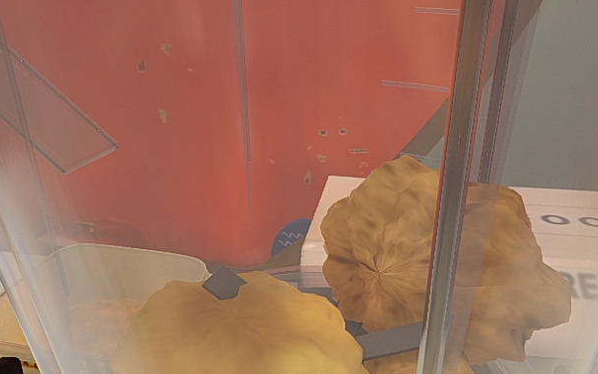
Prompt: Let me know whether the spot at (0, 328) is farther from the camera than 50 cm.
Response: no

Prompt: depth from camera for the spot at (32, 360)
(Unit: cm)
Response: 27.9 cm

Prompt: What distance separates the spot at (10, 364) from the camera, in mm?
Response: 100 mm

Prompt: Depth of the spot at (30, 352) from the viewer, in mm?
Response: 279 mm

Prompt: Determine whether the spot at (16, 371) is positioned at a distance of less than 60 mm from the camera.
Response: no

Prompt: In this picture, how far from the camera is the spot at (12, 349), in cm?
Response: 28.1 cm

